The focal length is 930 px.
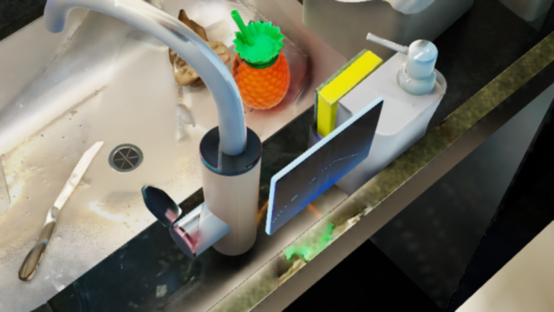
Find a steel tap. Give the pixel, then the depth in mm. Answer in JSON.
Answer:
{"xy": [229, 182], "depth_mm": 844}

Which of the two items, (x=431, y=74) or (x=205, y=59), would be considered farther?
(x=431, y=74)

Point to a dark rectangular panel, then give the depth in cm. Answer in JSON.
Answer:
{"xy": [315, 164], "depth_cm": 73.3}

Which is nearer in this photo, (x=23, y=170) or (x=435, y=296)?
(x=23, y=170)

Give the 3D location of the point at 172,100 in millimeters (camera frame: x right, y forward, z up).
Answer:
(-142, 1267, 75)

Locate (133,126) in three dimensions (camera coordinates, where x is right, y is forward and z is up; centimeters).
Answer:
(-19.2, 124.4, 4.0)

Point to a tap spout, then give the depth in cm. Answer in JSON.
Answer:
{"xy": [166, 28], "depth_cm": 73.2}

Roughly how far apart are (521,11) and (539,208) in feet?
3.185

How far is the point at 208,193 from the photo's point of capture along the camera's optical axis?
88.6 centimetres

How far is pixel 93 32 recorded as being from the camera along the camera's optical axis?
1262mm

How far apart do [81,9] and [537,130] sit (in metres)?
0.638

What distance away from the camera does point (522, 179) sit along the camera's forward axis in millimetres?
1894

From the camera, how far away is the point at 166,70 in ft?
4.243

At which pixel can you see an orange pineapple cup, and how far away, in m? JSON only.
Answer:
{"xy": [247, 81], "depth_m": 1.194}

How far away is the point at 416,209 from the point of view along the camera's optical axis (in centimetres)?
164.9

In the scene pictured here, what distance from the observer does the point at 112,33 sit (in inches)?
50.50

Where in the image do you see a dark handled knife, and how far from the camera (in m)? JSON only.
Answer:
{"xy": [38, 249], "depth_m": 1.132}

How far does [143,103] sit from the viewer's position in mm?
1263

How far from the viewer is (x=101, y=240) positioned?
1.154 m

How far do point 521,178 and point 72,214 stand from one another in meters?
1.033

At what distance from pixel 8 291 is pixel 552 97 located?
2.361ft

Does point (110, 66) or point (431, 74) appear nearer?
point (431, 74)
